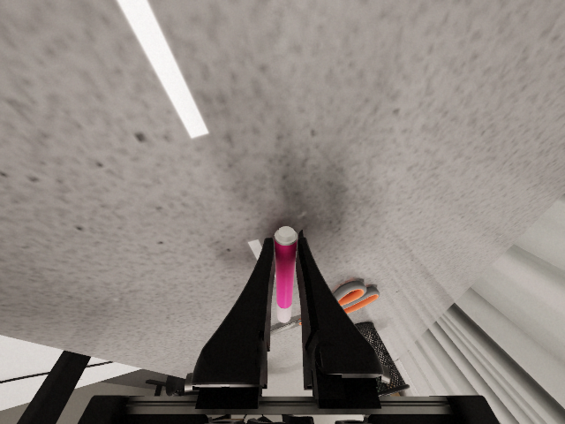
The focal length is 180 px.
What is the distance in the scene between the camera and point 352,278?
231mm

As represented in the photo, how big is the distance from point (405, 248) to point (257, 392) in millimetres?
213

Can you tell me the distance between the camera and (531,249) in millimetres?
259

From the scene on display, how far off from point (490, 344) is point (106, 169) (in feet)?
2.300

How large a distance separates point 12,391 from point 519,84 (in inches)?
44.35

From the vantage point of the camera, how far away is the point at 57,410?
0.251 meters

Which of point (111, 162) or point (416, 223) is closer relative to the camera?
point (111, 162)

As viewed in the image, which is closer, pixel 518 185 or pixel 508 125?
pixel 508 125

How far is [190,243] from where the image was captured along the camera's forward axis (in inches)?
5.55

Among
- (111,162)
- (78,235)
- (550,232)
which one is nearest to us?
(111,162)

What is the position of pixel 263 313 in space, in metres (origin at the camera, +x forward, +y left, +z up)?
(0.075, 0.008, -0.043)

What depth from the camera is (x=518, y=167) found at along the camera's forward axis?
159 millimetres

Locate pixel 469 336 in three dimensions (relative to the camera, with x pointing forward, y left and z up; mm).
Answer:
(410, -435, -289)

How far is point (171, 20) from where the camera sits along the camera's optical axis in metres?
0.069

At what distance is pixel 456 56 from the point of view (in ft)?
0.312

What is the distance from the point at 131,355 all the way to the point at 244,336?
0.312 meters

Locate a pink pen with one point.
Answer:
(285, 240)

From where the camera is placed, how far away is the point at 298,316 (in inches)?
10.85
